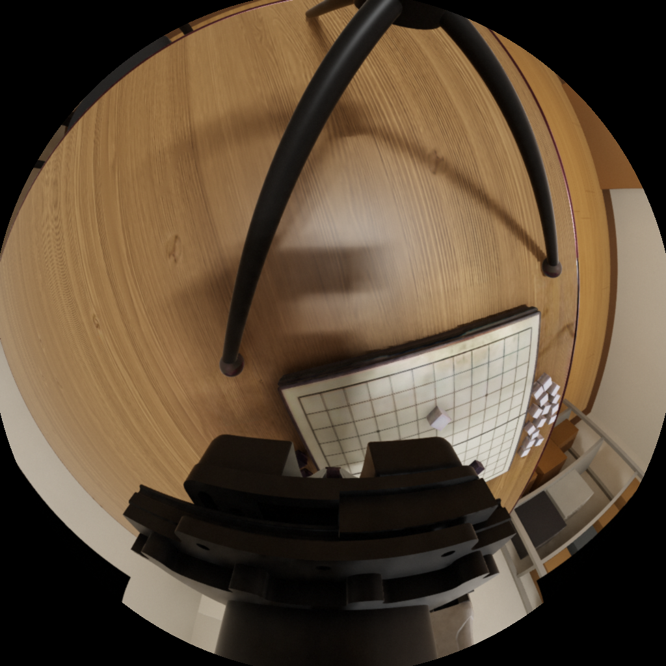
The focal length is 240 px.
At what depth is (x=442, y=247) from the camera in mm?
125

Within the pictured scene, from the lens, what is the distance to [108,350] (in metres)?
0.144

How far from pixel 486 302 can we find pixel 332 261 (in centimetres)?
10.6

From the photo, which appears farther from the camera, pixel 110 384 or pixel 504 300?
pixel 110 384

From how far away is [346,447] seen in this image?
153mm

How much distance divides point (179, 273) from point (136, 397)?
0.132 metres

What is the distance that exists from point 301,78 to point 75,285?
0.255m

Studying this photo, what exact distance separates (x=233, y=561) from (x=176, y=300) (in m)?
0.152

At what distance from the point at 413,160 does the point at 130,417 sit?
0.324 m

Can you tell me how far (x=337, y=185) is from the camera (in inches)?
4.46

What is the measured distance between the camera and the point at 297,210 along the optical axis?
0.387ft

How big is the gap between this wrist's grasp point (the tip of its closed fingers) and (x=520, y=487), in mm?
344

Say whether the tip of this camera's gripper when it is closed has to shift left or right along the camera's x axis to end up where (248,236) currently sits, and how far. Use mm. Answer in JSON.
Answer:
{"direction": "left", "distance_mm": 29}

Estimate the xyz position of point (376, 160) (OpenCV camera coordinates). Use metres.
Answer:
(0.025, -0.098, 0.108)

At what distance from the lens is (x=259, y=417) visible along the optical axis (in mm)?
163

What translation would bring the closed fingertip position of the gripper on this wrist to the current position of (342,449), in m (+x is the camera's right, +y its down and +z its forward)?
(0.007, -0.012, 0.013)

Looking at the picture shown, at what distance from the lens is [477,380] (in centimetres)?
13.7

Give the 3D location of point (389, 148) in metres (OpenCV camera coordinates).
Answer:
(0.033, -0.107, 0.105)

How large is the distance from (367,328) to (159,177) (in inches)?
6.91

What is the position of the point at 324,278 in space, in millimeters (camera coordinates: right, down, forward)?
(-5, -31, 131)

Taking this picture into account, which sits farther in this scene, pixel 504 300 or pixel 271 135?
pixel 504 300

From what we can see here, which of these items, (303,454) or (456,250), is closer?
(456,250)

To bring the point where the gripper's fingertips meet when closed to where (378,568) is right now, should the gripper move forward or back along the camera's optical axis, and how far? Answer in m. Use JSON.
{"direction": "back", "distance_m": 0.117}

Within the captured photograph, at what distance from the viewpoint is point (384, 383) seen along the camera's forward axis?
0.136 metres

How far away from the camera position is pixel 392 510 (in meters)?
0.031
